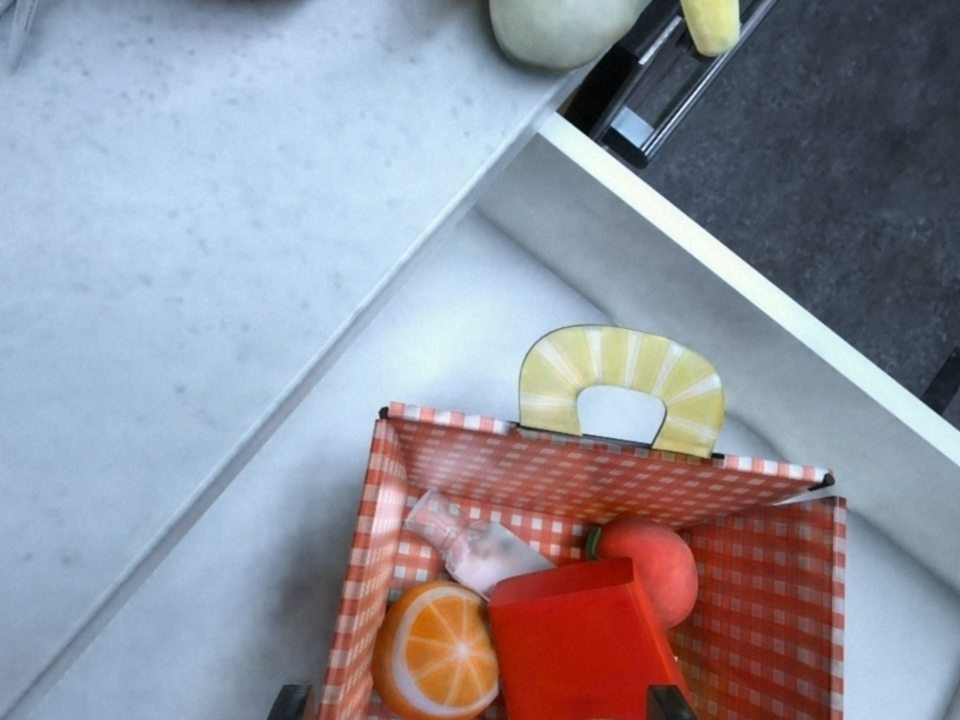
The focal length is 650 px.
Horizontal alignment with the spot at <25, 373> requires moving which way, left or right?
Confirmed: left.
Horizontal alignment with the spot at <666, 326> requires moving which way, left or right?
Confirmed: right.
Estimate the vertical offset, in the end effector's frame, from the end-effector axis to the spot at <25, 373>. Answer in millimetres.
Move the gripper 78 millimetres up.
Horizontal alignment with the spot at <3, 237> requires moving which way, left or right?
Confirmed: left.
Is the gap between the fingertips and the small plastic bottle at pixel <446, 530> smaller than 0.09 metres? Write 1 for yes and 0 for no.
0
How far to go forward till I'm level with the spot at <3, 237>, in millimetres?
16 millimetres along the approach axis.
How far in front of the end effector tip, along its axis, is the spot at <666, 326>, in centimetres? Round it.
18 centimetres.
